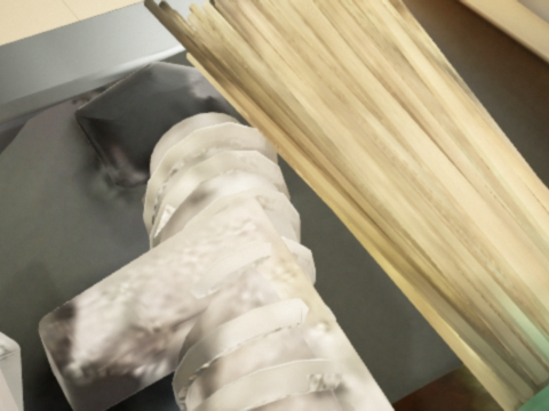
How far is the off-white cord coil seen at (222, 203) from where the picture was taken in cm?
Approx. 17.7 centimetres
Is pixel (50, 295) in front of pixel (138, 323), as seen from the camera?
No
Tell me the distance from the viewpoint to pixel (543, 215). [cm]
Approx. 17.0 centimetres
how far away is pixel (238, 188) from the camera in this shot
[cm]
Approx. 18.4 centimetres
Where along the depth axis is pixel (360, 191), counting from the camera in cm?
Approx. 19.4 centimetres
From the camera, how far is pixel (344, 82) in cm?
Approx. 20.2 centimetres
